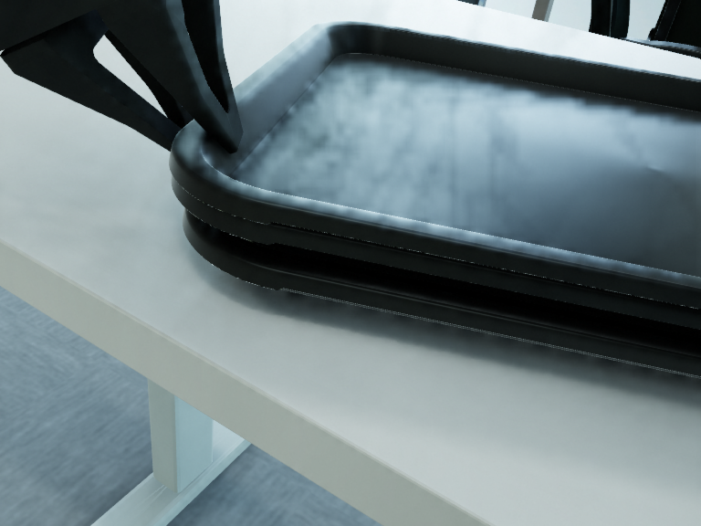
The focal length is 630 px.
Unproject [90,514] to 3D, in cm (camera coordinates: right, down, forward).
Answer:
(-38.9, 37.6, 93.7)

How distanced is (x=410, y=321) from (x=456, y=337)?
0.017 m

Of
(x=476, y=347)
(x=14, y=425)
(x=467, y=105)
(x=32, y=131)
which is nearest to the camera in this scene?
(x=476, y=347)

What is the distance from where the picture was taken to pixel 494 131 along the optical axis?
33.6 centimetres

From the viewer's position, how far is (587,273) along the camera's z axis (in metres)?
0.185

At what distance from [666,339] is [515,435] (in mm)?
60

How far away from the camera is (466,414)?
7.56 inches

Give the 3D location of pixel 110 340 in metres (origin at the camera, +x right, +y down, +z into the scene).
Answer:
(-0.085, 0.027, 0.223)

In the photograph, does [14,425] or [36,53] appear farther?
[14,425]

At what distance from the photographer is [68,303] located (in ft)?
0.751

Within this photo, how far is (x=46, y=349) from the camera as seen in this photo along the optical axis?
3.980ft

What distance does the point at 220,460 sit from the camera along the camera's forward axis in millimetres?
1012

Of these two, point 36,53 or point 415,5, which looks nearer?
point 36,53

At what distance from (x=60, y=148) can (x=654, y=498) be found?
0.291 meters

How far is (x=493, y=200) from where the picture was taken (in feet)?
0.855

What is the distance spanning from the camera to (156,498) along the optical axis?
93.8cm

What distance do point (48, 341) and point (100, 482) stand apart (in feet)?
1.223
